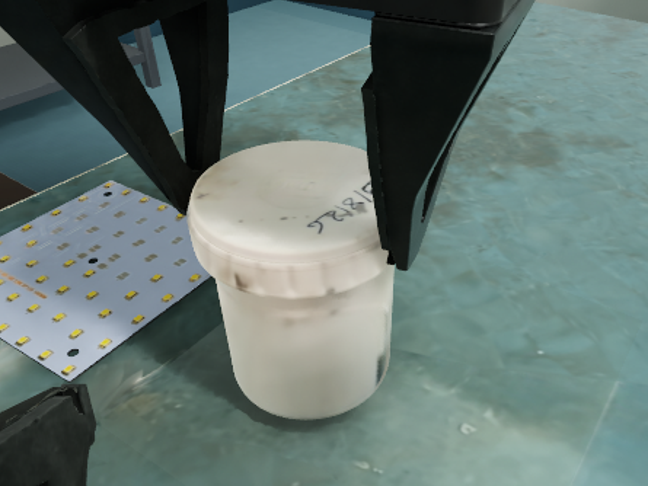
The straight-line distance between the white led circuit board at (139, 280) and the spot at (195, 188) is 10.6 cm.
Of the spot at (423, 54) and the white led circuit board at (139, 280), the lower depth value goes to the spot at (423, 54).
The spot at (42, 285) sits 26.8 cm from the camera.
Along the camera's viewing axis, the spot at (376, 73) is 10.7 cm out.
